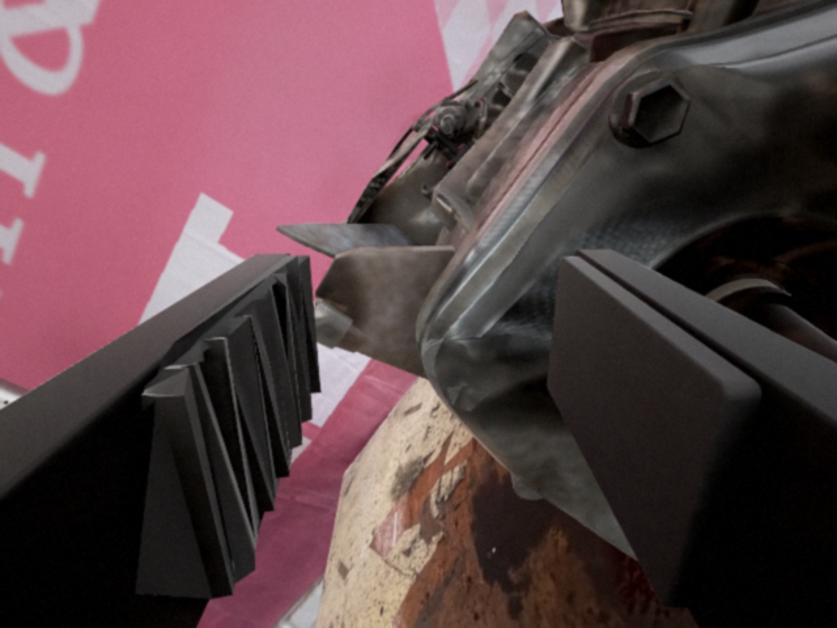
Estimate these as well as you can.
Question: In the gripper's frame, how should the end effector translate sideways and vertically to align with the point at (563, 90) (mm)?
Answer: 43 millimetres right, then 48 millimetres up

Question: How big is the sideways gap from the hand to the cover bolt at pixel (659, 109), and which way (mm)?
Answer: 46 millimetres right

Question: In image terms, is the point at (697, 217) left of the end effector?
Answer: no

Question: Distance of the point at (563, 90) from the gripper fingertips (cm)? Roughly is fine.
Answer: 10 centimetres

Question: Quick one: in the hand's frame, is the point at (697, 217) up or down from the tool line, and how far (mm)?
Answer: 16 millimetres up

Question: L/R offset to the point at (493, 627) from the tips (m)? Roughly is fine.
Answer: 0.04 metres right

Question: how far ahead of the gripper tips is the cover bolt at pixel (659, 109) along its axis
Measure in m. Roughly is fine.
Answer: 0.02 metres

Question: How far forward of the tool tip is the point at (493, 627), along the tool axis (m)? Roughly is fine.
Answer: 0.10 metres

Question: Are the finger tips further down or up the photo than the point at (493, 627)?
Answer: up

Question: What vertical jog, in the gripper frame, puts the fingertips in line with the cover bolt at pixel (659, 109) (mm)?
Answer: 39 millimetres up

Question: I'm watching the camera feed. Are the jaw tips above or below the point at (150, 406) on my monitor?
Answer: above

